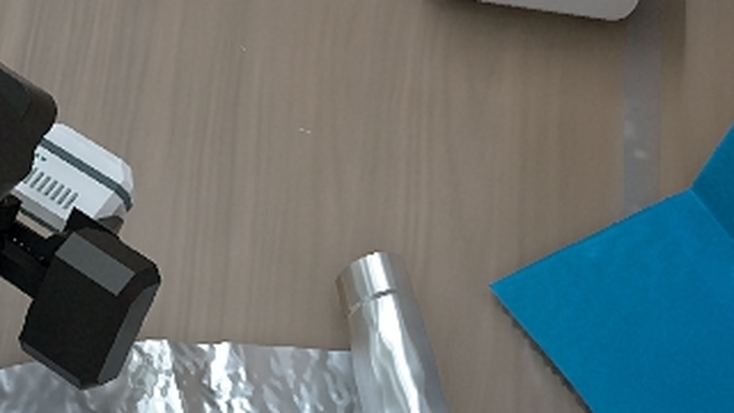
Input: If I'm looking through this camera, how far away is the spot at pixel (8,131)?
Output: 0.90 m.
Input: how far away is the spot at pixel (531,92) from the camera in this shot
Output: 1.31 m.
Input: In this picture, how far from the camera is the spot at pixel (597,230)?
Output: 1.27 m.
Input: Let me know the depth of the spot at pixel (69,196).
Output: 1.08 m.
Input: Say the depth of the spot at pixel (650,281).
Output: 1.25 m.
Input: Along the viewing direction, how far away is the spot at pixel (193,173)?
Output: 1.25 m.
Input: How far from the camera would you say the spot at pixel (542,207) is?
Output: 1.27 m.
